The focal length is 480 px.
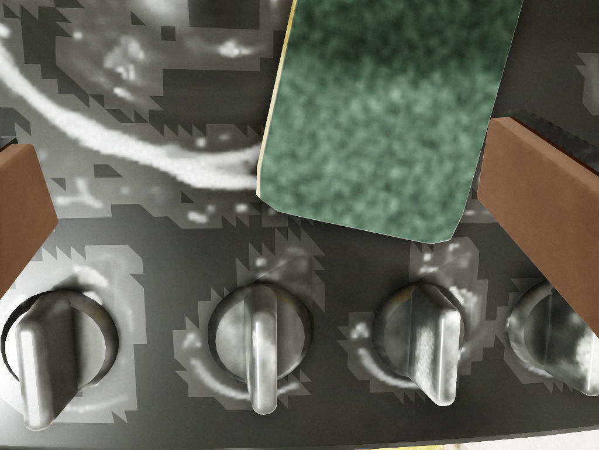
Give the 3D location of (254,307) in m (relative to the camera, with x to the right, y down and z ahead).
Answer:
(-0.016, 0.029, 0.167)

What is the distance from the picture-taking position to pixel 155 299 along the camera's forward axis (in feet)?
0.605

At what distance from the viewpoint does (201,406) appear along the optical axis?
0.195 metres

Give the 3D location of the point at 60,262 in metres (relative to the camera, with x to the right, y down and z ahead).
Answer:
(-0.089, 0.014, 0.177)

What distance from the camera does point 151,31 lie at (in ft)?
0.560

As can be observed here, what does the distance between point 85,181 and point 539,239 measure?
0.509 feet

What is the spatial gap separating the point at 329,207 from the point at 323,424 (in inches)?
3.92

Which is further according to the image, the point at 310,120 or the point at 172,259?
the point at 172,259

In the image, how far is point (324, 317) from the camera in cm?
19.6

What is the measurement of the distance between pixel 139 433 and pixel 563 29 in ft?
0.769

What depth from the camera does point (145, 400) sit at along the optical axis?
0.191 meters

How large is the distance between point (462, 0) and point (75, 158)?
0.145 metres

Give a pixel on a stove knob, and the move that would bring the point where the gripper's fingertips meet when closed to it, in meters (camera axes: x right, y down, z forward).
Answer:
(58, 323), offset (-0.078, 0.043, 0.083)

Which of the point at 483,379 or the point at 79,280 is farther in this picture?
the point at 483,379

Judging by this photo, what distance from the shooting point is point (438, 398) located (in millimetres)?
177

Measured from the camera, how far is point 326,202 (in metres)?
0.164

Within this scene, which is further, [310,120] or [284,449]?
[284,449]

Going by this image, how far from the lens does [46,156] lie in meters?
0.170
